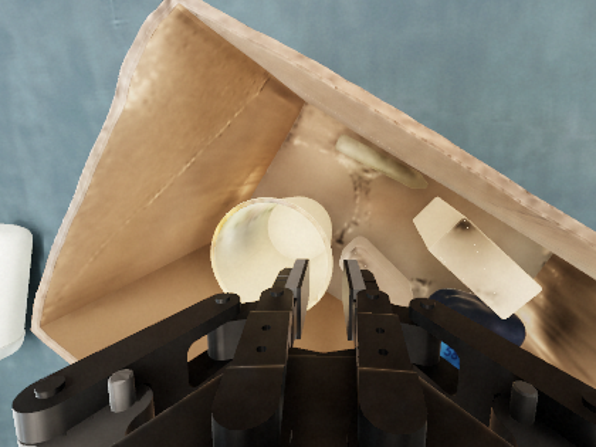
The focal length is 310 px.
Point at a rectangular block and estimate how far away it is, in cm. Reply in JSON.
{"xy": [468, 243], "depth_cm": 16.0}
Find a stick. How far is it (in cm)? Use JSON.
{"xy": [388, 162], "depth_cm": 21.9}
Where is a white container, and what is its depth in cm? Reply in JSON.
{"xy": [0, 300], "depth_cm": 27.5}
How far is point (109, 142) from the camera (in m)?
0.098
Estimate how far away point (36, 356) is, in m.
0.325
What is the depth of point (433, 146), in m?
0.082
